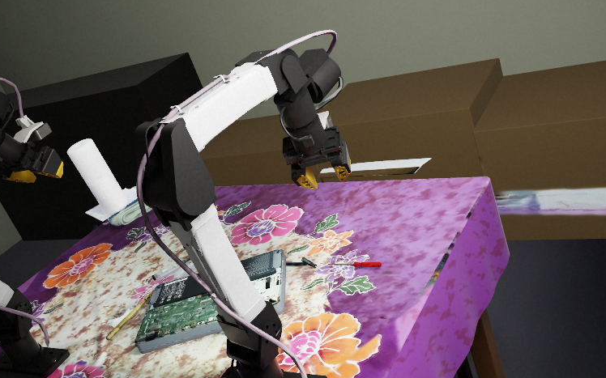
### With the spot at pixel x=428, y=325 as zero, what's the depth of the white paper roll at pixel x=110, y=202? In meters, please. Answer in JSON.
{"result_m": 0.75}

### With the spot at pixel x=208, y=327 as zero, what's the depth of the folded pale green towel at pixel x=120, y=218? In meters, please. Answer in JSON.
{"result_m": 0.65}

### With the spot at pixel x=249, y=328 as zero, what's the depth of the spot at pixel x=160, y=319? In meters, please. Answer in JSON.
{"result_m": 0.36}

